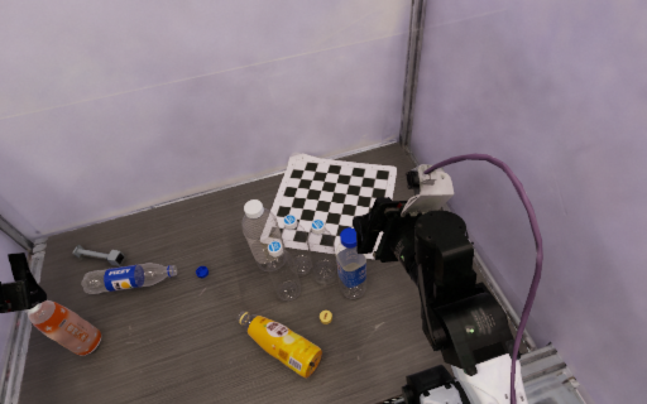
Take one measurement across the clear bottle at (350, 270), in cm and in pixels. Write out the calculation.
Actual size ≈ 6.3 cm
Endpoints: (337, 270), (366, 270)
Size in pixels = 366 − 337 = 29 px
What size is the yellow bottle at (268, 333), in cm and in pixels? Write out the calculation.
Actual size ≈ 21.8 cm
Endpoints: (238, 313), (319, 367)
Size in pixels = √((319 − 238)² + (367 − 313)²) = 97 px
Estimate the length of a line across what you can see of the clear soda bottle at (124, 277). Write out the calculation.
Actual size ≈ 23.4 cm
Endpoints: (81, 284), (176, 270)
Size in pixels = √((176 − 81)² + (284 − 270)²) = 96 px
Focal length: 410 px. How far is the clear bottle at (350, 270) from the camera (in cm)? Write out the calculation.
Distance from the camera = focal length × actual size / size in pixels = 410 × 6.3 / 29 = 89.1 cm
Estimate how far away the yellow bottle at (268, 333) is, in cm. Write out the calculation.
Distance from the camera = focal length × actual size / size in pixels = 410 × 21.8 / 97 = 92.1 cm
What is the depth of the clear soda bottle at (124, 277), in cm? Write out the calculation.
Distance from the camera = focal length × actual size / size in pixels = 410 × 23.4 / 96 = 99.9 cm
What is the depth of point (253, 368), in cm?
90.1
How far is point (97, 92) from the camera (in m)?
0.94
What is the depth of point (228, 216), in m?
1.17
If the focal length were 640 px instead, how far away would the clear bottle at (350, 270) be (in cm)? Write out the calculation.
Distance from the camera = focal length × actual size / size in pixels = 640 × 6.3 / 29 = 139.0 cm
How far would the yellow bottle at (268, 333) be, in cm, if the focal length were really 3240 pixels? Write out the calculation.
Distance from the camera = focal length × actual size / size in pixels = 3240 × 21.8 / 97 = 728.2 cm
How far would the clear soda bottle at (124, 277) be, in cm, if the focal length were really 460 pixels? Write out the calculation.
Distance from the camera = focal length × actual size / size in pixels = 460 × 23.4 / 96 = 112.1 cm
